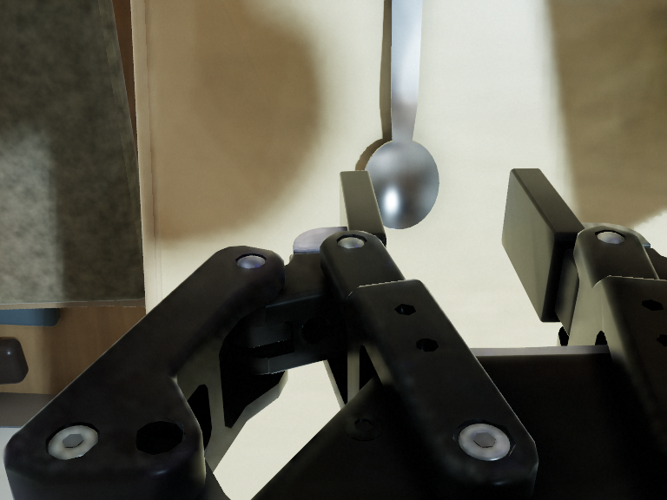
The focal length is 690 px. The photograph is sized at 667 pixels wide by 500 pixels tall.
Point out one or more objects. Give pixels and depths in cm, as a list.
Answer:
- spoon (405,201): 31.7 cm

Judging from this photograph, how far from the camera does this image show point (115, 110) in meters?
0.650

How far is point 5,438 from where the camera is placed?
1.180 meters

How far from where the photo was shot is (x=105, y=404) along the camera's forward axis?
0.286 feet

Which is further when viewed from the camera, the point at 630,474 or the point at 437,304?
the point at 437,304

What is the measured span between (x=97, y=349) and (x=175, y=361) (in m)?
1.224

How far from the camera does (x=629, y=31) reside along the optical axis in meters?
0.289

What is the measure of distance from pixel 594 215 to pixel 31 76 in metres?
0.518

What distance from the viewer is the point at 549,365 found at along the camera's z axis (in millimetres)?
99

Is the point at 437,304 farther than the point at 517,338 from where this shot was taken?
No

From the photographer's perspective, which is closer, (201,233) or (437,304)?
(437,304)

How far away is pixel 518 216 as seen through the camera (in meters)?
0.162

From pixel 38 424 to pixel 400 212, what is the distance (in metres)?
0.246

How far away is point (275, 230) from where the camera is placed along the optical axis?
0.326 meters

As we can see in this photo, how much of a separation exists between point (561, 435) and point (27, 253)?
2.338ft

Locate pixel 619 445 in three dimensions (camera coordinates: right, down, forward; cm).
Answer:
(3.5, 2.4, 8.4)

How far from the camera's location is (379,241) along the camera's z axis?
12.7 cm

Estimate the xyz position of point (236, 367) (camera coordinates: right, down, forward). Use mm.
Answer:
(-18, 22, 127)
